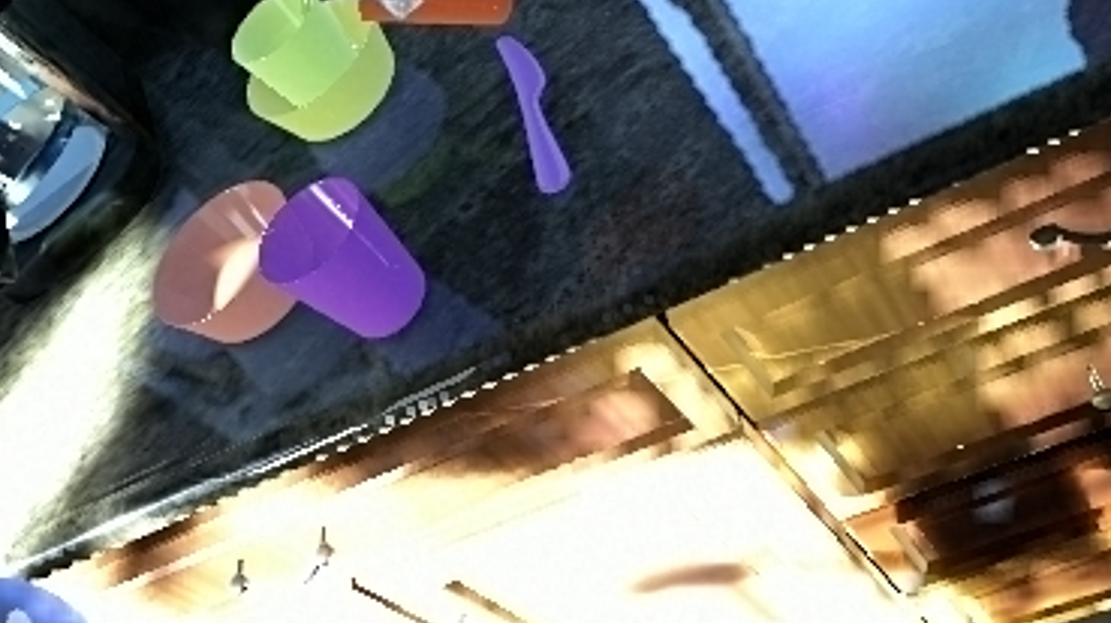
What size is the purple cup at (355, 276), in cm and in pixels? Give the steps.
True size ≈ 10.4 cm
Edges: (283, 205), (403, 324)
Size in the image = sqrt((403 - 283)^2 + (324 - 205)^2) = 169 px
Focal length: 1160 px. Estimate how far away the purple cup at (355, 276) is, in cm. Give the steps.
Depth = focal length * true size / size in the image = 1160 * 10.4 / 169 = 71.4 cm
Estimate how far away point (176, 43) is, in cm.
111.7
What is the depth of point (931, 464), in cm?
89.4
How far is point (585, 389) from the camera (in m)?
0.765
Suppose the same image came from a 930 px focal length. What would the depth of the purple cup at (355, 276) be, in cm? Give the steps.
Depth = focal length * true size / size in the image = 930 * 10.4 / 169 = 57.2 cm
